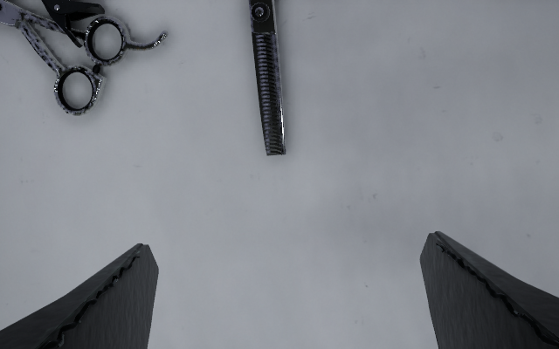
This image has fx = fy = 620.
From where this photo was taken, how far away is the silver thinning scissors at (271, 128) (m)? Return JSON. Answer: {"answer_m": 0.316}
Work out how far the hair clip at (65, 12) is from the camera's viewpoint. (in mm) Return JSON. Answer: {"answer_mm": 323}
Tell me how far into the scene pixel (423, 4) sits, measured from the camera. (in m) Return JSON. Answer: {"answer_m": 0.296}
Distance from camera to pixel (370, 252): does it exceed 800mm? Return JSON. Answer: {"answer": false}
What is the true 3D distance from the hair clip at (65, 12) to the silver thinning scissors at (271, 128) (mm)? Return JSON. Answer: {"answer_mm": 123}
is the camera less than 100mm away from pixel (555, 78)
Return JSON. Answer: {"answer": false}
